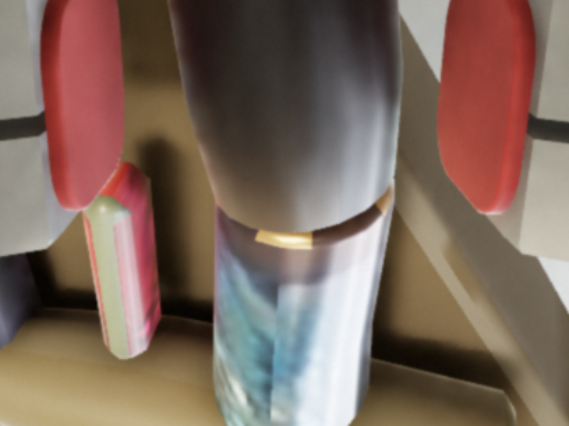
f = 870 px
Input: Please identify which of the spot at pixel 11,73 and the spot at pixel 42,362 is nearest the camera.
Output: spot at pixel 11,73
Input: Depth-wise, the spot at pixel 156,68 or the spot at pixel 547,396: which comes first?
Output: spot at pixel 156,68
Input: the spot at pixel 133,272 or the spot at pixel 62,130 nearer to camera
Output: spot at pixel 62,130
